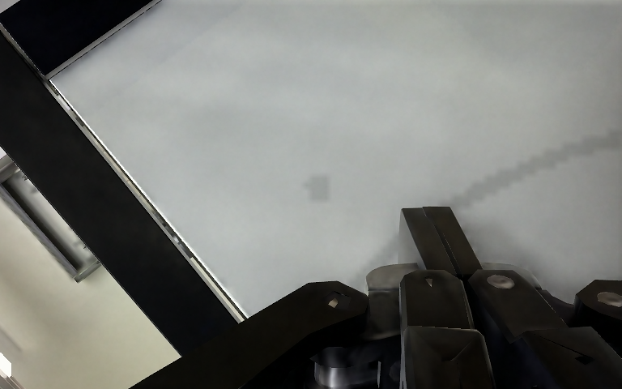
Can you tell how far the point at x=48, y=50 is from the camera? 348 millimeters
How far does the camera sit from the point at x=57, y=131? 353 millimeters
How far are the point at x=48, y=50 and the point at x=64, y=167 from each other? 60 millimeters
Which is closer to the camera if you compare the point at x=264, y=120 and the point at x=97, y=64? The point at x=264, y=120
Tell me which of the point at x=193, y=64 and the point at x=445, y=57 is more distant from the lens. The point at x=193, y=64
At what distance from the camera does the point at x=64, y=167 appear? 355 millimeters
